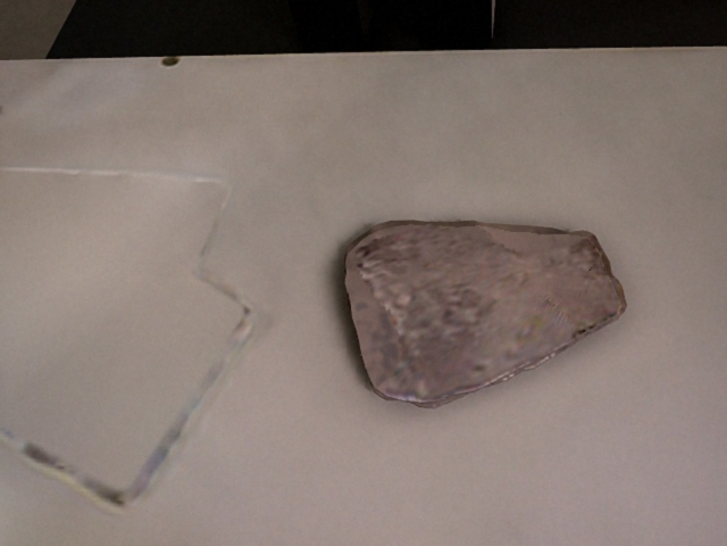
What distance is the surface at 370,6 from the camera at? (in cm) Return JSON.
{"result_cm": 49.9}
What distance is the surface at 150,15 from the camera at? (in cm) Return JSON.
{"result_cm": 55.3}
What distance is the surface at 607,304 from the camera at? (in cm) Return JSON.
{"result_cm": 14.4}
